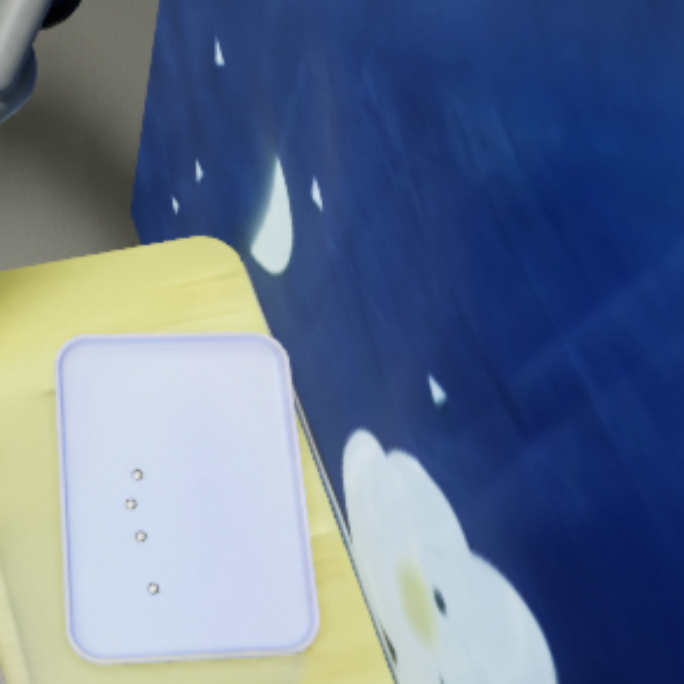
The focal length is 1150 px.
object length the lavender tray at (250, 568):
31 centimetres.
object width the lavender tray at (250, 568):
22 centimetres.
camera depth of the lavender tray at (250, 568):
102 centimetres.
